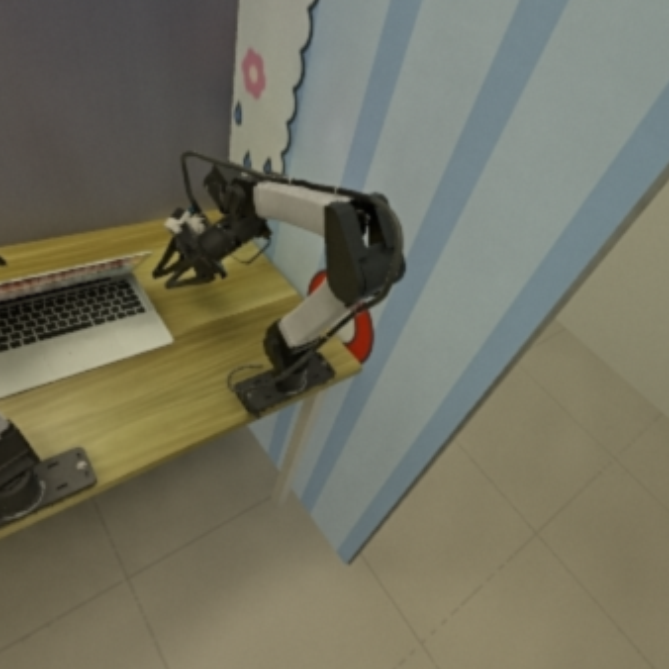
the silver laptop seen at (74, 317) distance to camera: 0.9 m
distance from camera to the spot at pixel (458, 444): 1.9 m
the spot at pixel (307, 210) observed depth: 0.7 m
